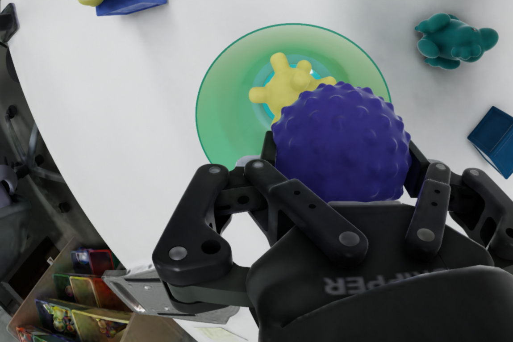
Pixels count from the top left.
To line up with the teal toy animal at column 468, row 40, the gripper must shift right.
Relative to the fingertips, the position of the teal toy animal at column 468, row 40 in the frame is higher.
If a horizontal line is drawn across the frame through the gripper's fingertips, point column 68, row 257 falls below it.
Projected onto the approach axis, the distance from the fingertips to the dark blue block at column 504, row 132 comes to 7 centimetres.
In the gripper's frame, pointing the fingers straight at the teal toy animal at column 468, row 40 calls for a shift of 12 centimetres to the right and 7 centimetres up.
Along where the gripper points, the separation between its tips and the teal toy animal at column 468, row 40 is 5 centimetres.
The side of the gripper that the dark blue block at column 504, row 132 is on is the right.
